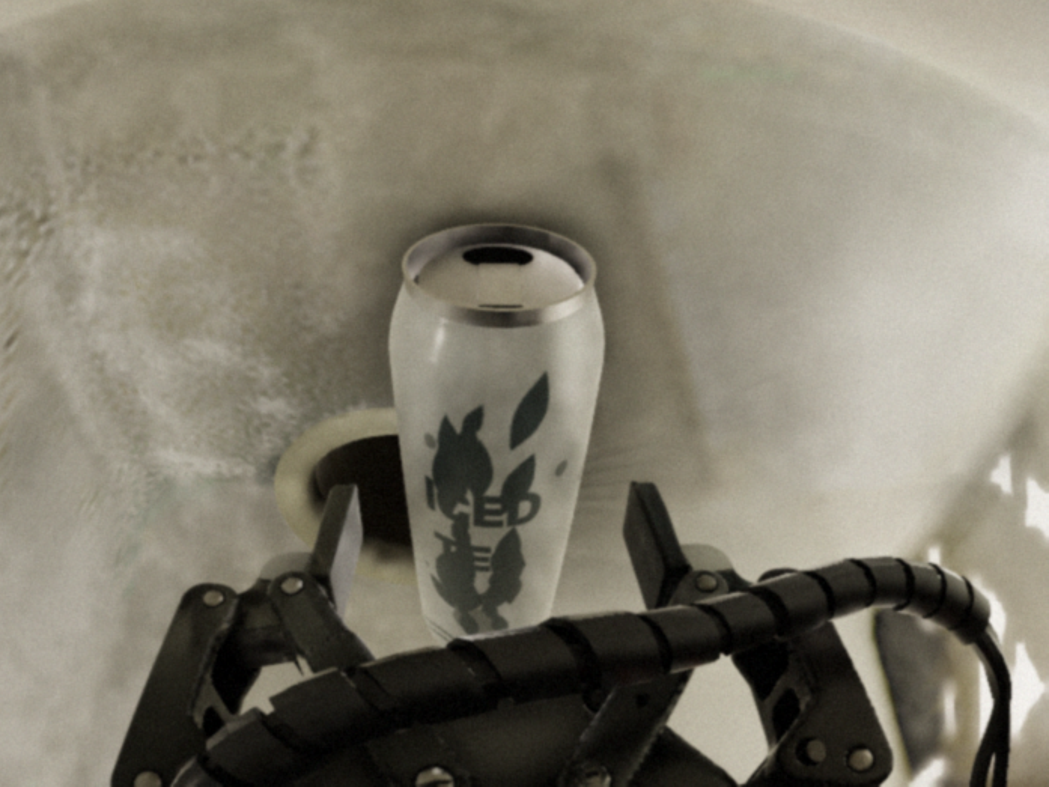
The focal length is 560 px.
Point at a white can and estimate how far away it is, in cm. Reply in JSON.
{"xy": [477, 292], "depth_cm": 11.2}
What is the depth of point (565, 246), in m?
0.129
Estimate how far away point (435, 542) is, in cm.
14.6
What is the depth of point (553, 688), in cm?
6.4
